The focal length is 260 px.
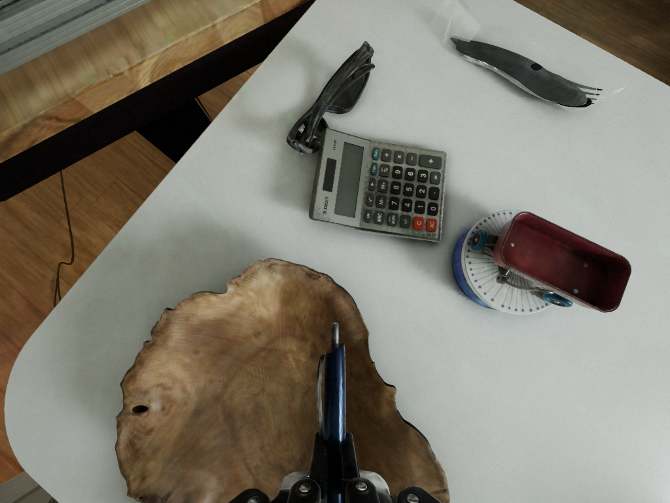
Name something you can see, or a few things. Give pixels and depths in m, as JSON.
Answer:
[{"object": "black sunglasses", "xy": [347, 97], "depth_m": 0.309}, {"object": "calculator", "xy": [351, 196], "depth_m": 0.278}, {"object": "pen", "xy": [334, 368], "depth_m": 0.134}, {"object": "red toy wagon", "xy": [534, 255], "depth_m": 0.228}]

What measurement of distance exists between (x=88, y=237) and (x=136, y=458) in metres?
1.17

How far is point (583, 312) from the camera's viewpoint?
27.7 centimetres

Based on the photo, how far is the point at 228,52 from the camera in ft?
1.17

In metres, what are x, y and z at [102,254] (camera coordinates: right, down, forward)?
(-0.258, 0.003, 0.289)

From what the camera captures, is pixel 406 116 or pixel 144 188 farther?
pixel 144 188

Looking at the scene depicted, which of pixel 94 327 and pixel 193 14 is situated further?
pixel 193 14

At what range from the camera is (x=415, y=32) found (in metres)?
0.33

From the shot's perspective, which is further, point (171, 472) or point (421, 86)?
point (421, 86)

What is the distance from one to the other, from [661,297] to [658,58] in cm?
164.9

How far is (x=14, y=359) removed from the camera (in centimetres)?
96.2

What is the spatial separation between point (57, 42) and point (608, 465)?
744mm

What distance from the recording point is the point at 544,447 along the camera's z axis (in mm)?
258

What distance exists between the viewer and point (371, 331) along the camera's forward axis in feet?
0.90

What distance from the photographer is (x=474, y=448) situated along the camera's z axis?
258 millimetres

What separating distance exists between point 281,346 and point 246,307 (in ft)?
0.17

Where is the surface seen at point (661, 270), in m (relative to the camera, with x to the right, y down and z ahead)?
(0.354, 0.020, 0.283)

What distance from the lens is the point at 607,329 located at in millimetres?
274
